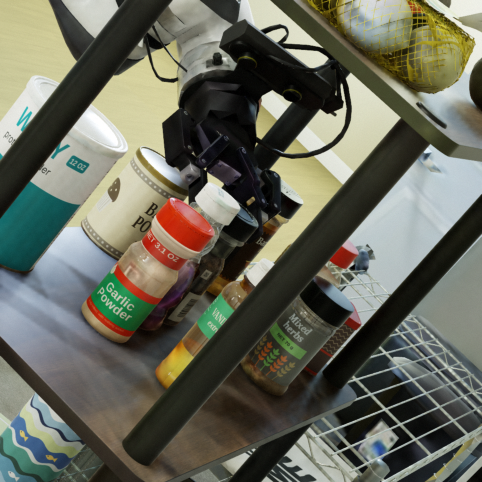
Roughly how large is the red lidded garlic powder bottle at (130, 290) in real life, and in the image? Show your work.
Physical size ≈ 10.9 cm
Edges: (97, 331), (174, 238)
Apparent size = √((174 − 97)² + (331 − 238)²) = 121 px
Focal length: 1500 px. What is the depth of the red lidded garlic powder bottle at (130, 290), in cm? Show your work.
Distance from the camera = focal length × physical size ÷ apparent size = 1500 × 10.9 ÷ 121 = 135.1 cm
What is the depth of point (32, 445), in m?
1.579
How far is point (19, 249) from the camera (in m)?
1.291
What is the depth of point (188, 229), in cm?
129.3
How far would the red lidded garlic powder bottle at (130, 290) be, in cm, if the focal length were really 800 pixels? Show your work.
Distance from the camera = focal length × physical size ÷ apparent size = 800 × 10.9 ÷ 121 = 72.1 cm
